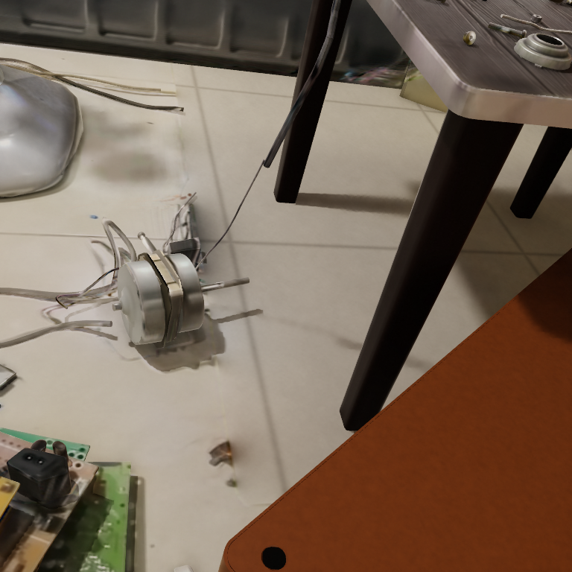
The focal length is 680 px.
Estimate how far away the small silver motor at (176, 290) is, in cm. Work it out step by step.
Actual size ≈ 9.9 cm
Opposite edges: (154, 344), (190, 260)
Apparent size = sqrt((190 - 154)^2 + (344 - 260)^2) = 91 px
Distance from the camera = focal length * actual size / apparent size = 680 * 9.9 / 91 = 74.0 cm
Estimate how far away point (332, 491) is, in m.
0.360
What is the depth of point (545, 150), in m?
1.071
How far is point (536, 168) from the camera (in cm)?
109.2
